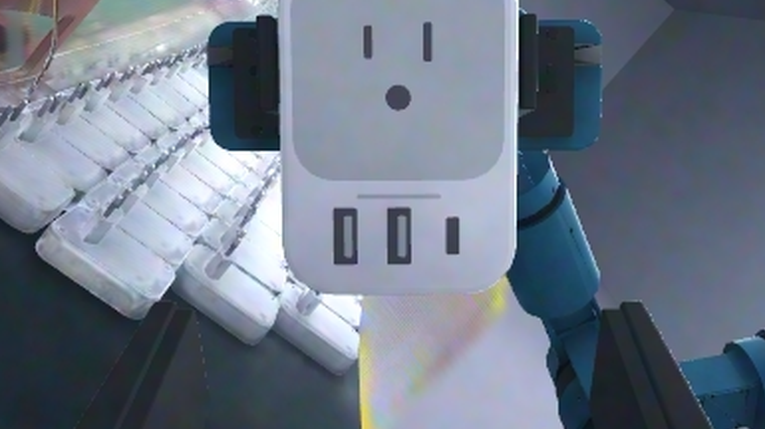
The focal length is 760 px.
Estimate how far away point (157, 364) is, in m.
0.115
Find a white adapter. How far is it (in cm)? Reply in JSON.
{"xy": [446, 78], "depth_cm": 18.7}
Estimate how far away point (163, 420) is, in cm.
11.3
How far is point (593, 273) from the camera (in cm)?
57.6
